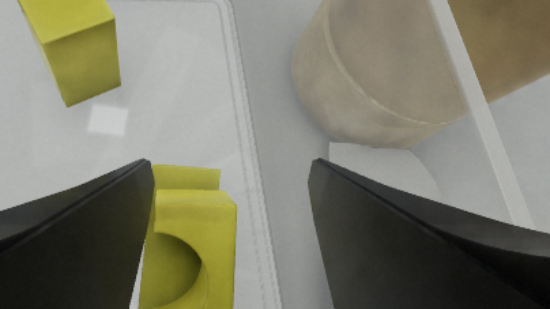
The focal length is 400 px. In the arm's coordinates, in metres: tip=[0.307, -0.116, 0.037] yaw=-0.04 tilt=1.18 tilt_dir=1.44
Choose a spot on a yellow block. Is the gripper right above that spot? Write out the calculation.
Yellow block: at (87, 44)
Where the gripper would land: (207, 196)
Error right in the picture ≈ -0.051 m
Error up in the picture ≈ 0.056 m
Picture right, in the arm's axes = (cos(yaw), sin(yaw)) = (cos(-0.04), sin(-0.04)) = (0.999, -0.040)
Picture up, in the arm's axes = (-sin(yaw), cos(yaw)) = (0.040, 0.999)
Move = error right × picture right + error up × picture up = -0.051 × (0.999, -0.040) + 0.056 × (0.040, 0.999) = (-0.049, 0.058) m
New position = tip + move = (0.307, -0.116) + (-0.049, 0.058) = (0.258, -0.058) m
Length of the move = √((-0.049)² + 0.058²) = 0.076 m
Lined up (within 0.02 m)? 0.076 ≥ 0.02, so no
